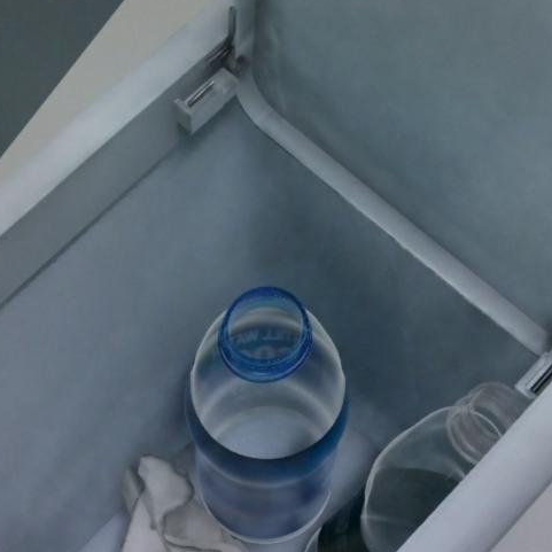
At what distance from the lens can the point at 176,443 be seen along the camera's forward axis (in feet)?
2.443

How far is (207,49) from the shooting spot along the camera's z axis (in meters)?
0.474

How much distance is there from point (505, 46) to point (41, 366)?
0.240 m

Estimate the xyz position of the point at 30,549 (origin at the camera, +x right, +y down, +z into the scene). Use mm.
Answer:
(-116, 129, 672)

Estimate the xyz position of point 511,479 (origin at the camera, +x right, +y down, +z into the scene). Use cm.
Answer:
(6.8, 5.9, 41.2)

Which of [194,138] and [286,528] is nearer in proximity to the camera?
[194,138]

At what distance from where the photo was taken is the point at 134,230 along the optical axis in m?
0.529

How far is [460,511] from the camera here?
40.8cm

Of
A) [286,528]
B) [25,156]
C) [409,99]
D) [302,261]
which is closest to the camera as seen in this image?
[409,99]

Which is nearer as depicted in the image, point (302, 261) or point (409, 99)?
point (409, 99)

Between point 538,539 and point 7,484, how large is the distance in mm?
298

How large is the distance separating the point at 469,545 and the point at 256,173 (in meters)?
0.223

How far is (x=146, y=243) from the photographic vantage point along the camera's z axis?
1.790ft

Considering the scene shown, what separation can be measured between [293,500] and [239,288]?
10.2cm

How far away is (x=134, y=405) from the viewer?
0.655 metres

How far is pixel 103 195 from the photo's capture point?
483 millimetres

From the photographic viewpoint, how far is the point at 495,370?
60.1 centimetres

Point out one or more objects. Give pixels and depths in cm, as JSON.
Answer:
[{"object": "crumpled tissue", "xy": [172, 488], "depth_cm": 70.1}, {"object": "plastic bottle", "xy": [263, 404], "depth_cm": 57.7}]
